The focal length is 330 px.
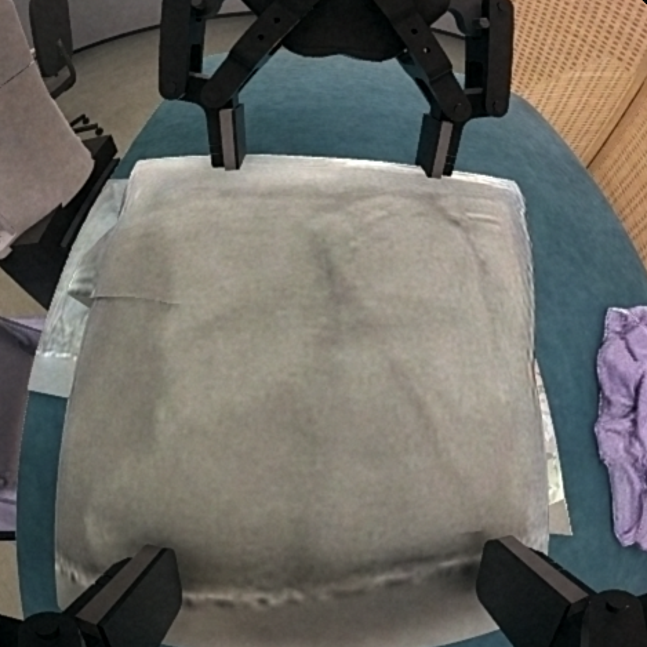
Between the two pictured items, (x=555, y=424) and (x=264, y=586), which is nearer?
(x=264, y=586)

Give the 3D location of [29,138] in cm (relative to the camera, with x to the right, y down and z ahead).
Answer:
(-25.1, -16.7, 17.2)

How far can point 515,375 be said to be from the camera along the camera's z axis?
0.102m

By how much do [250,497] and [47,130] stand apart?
340 mm

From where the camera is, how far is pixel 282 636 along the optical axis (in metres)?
0.064

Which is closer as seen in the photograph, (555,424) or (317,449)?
(317,449)

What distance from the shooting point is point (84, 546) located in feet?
0.212

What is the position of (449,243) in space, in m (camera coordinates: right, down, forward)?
(0.047, -0.030, 0.114)

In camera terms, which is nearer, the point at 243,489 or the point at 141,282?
the point at 243,489

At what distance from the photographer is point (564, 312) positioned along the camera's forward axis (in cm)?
24.7

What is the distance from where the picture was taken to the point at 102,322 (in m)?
0.102

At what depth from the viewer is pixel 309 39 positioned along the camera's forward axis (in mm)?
93

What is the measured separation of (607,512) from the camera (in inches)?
6.52

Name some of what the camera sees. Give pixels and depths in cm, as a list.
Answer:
- grey plastic bag [231,306]: 9.7 cm
- purple cloth [644,451]: 15.9 cm

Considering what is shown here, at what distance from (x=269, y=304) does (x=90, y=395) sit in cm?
6.9

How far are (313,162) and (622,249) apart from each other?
1.482 feet

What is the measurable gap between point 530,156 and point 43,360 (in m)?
0.610

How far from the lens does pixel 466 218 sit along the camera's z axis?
0.400ft
